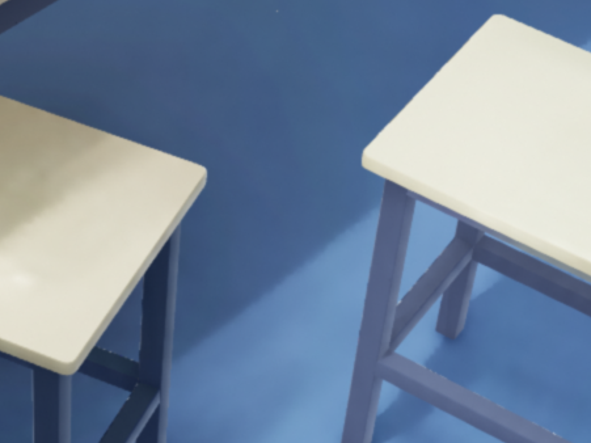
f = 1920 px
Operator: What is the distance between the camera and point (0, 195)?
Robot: The z-distance from the camera to point (0, 195) is 1.82 metres.
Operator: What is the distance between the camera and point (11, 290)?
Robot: Point (11, 290) appears at a camera distance of 1.73 metres.
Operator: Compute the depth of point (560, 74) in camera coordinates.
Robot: Looking through the camera, point (560, 74) is about 2.04 metres away.
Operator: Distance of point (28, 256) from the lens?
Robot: Point (28, 256) has a depth from the camera of 1.77 metres.
